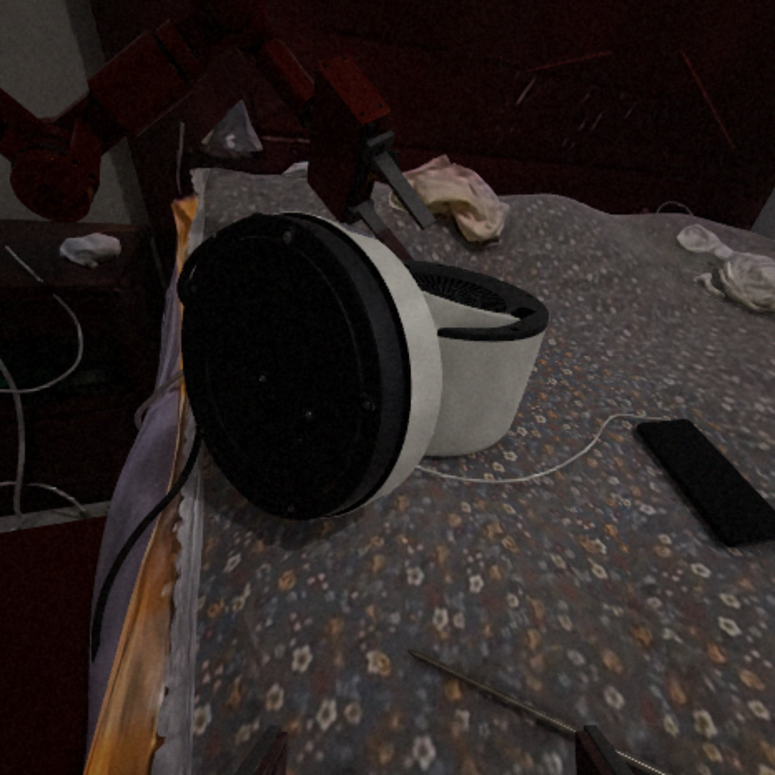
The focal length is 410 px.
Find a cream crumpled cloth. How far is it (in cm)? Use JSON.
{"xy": [479, 208], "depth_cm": 67.1}
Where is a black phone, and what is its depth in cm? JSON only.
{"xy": [722, 506], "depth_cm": 36.2}
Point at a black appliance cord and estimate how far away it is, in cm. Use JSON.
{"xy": [123, 549], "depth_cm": 32.8}
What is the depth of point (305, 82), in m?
0.473
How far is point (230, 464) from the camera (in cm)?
29.0
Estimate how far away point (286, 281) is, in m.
0.226
